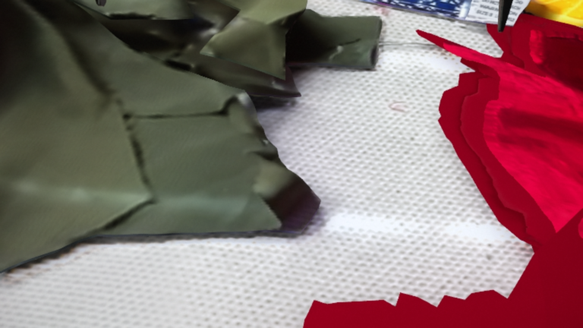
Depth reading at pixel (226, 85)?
about 0.514 metres
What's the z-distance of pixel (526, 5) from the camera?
about 0.574 metres
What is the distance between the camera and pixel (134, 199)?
about 0.464 metres
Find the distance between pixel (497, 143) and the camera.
about 0.490 metres
